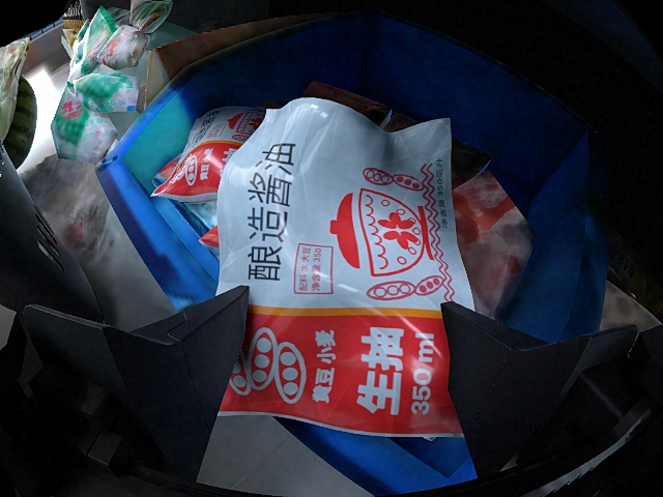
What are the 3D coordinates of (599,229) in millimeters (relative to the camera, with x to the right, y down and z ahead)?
(213, -15, 152)

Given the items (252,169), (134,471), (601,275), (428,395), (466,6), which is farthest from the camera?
(466,6)

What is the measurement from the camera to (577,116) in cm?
24.9

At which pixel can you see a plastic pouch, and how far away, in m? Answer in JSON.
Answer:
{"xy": [127, 37], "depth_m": 0.165}

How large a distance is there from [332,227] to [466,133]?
386 millimetres

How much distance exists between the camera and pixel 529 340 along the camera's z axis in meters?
0.062

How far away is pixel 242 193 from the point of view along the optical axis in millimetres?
104

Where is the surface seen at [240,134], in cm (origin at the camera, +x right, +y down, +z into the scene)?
(-7.7, -9.7, 21.7)

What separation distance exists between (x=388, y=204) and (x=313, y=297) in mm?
57

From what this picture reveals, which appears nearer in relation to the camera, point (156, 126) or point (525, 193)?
point (156, 126)

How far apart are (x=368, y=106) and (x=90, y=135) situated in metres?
0.314

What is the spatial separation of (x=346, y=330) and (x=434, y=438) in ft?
0.470

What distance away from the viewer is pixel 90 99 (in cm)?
18.3

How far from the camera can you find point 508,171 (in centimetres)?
36.7

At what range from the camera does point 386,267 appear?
0.094m

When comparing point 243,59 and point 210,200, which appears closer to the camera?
point 210,200

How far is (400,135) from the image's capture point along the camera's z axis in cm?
12.5

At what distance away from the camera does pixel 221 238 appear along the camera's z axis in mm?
112
